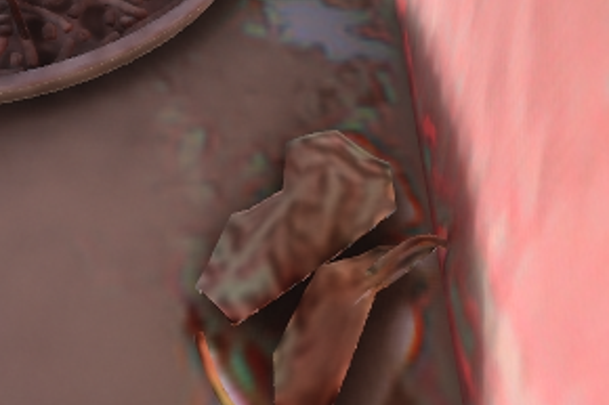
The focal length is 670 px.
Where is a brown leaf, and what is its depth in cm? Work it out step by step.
Position in the image: (303, 219)
Endpoints: (196, 289), (369, 155)
Span in pixels = √((369 − 196)² + (289 − 155)²) = 219 px
Actual span ≈ 5.0 cm
Depth = focal length × actual span / span in pixels = 670 × 5.0 / 219 = 15.3 cm
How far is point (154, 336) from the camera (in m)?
0.133
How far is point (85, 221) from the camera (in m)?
0.146
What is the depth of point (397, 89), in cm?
17.7
